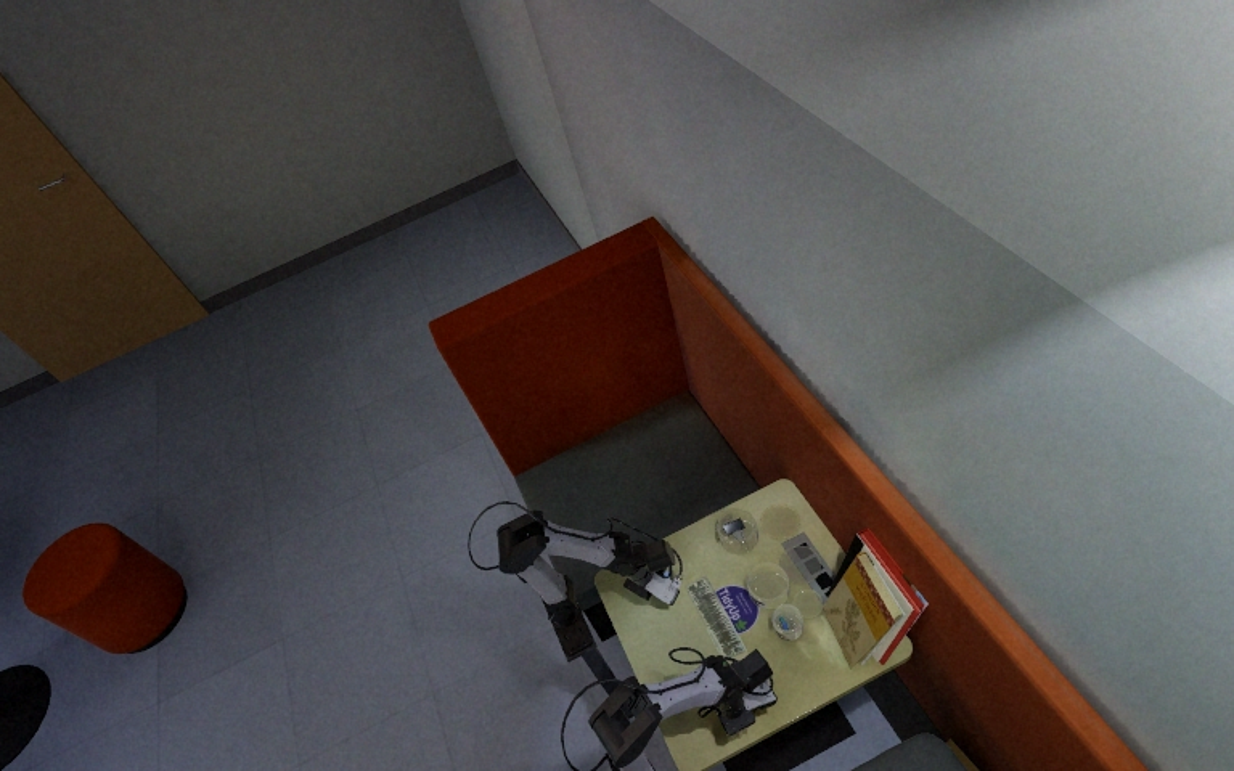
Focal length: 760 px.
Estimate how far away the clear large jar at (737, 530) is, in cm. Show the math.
Physical size: about 12.1 cm
Endpoints: (737, 507), (737, 554)
Apparent size = 554 - 507 = 47 px
Depth = focal length * physical size / apparent size = 760 * 12.1 / 47 = 195.7 cm
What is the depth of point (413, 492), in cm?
329.6
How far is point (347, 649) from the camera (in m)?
2.88
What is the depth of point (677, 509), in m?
2.44
